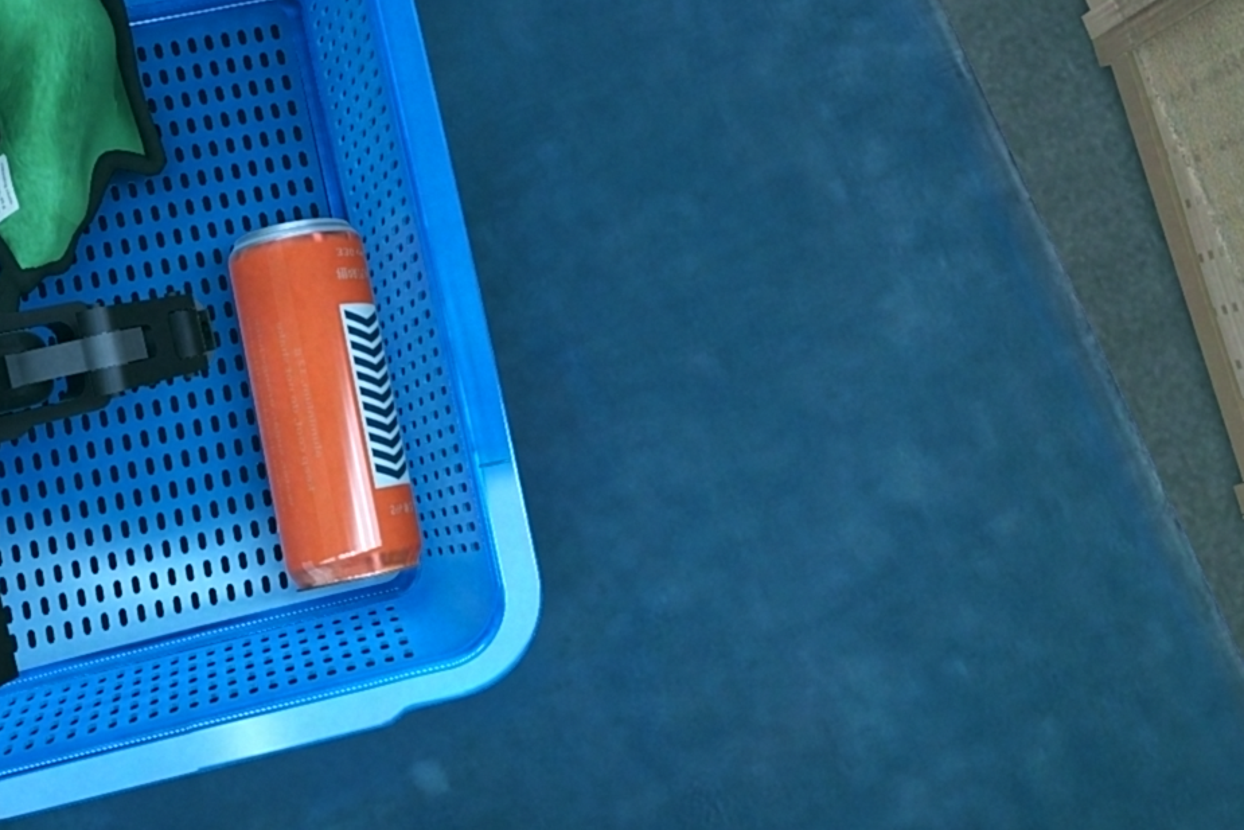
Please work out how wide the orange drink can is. 0.056 metres
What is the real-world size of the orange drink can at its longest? 0.147 metres
